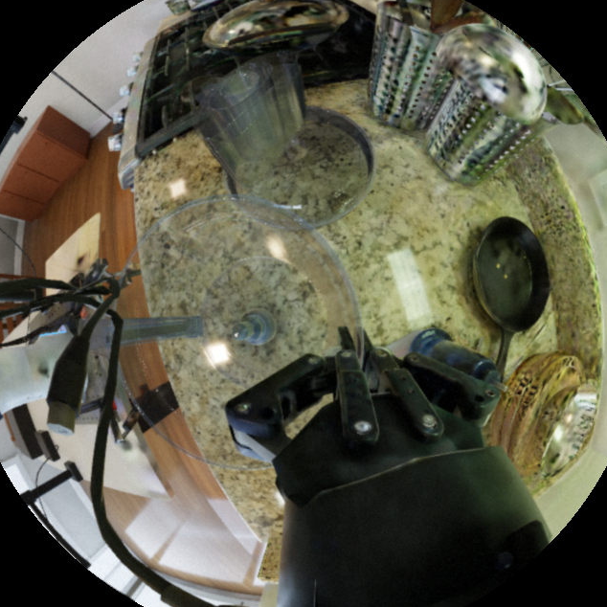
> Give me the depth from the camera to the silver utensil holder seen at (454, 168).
Roughly 0.236 m
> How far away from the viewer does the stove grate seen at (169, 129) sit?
Roughly 0.284 m
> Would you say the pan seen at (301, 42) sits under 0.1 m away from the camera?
No
